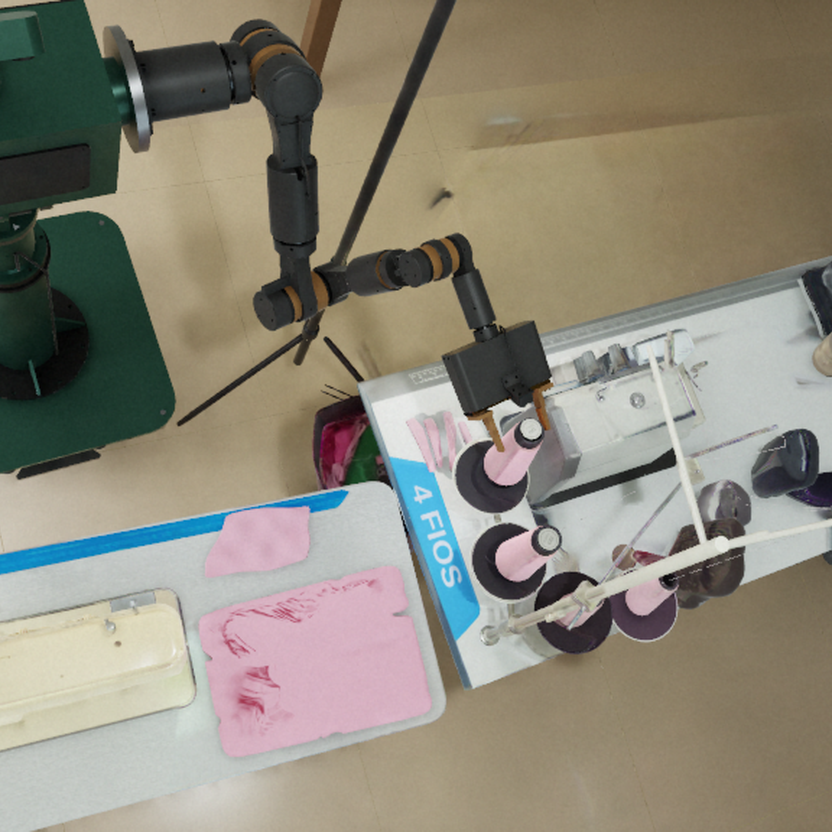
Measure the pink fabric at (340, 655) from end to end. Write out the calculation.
True span ~ 32.8 cm
Edge pixels: (210, 687), (417, 637)
Apparent span = sqrt((417 - 210)**2 + (687 - 637)**2) = 213 px
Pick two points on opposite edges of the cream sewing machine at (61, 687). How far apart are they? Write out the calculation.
True span ~ 18.1 cm
Edge pixels: (45, 612), (71, 734)
Apparent span = sqrt((71 - 45)**2 + (734 - 612)**2) = 125 px
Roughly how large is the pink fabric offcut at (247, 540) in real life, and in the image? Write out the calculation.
True span ~ 14.9 cm
Edge pixels: (214, 545), (308, 533)
Apparent span = sqrt((308 - 214)**2 + (545 - 533)**2) = 95 px
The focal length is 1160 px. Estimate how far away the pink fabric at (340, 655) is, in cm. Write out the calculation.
Distance = focal length * true span / apparent span = 1160 * 32.8 / 213 = 178.6 cm
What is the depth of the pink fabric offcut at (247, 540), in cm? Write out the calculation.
Distance = focal length * true span / apparent span = 1160 * 14.9 / 95 = 181.9 cm
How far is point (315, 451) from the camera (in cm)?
220.4
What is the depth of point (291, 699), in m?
1.775
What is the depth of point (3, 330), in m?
2.083
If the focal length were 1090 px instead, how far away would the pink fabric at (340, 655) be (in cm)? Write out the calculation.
Distance = focal length * true span / apparent span = 1090 * 32.8 / 213 = 167.8 cm
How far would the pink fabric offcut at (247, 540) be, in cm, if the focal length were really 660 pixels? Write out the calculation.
Distance = focal length * true span / apparent span = 660 * 14.9 / 95 = 103.5 cm
